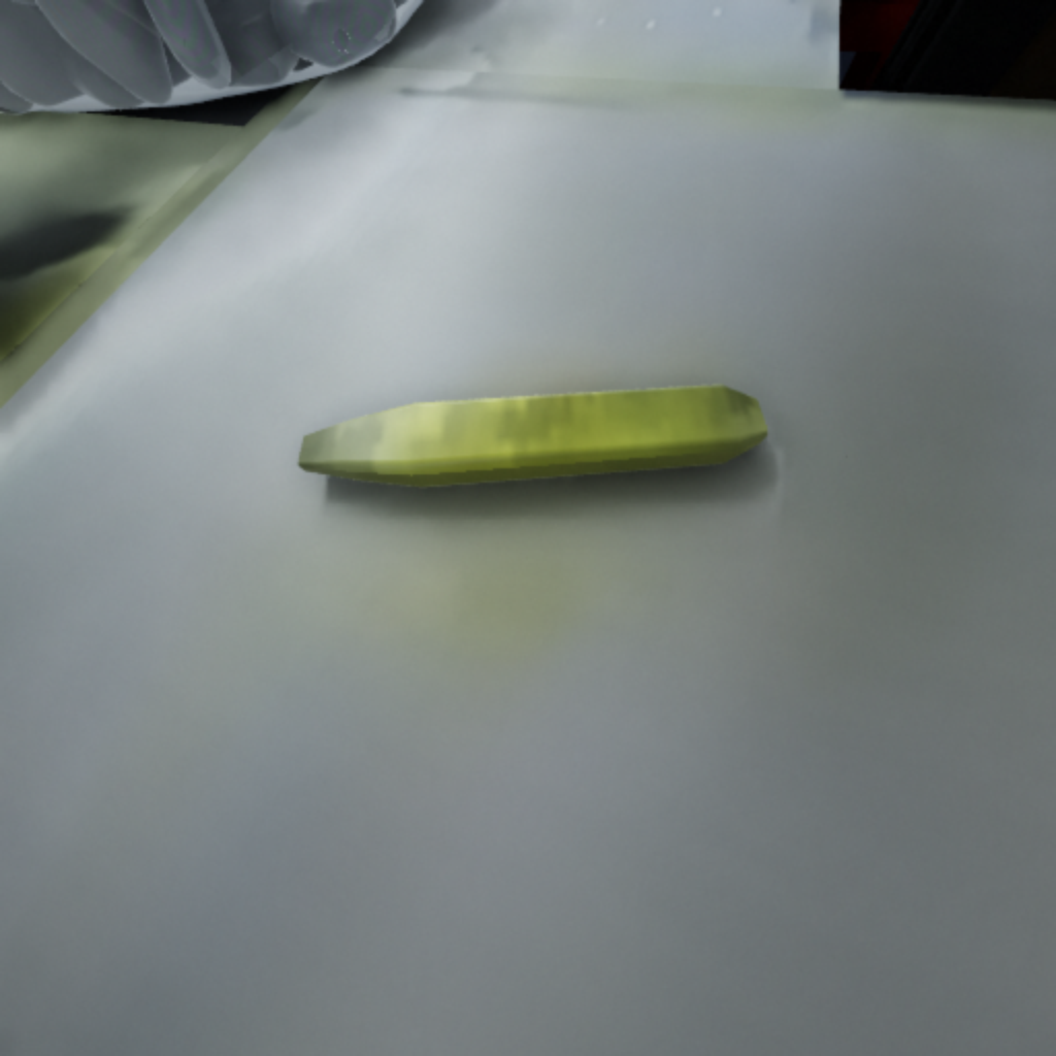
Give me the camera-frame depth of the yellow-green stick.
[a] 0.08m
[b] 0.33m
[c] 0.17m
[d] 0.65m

[a]

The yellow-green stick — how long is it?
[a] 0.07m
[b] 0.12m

[b]

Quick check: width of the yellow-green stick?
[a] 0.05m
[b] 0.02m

[b]

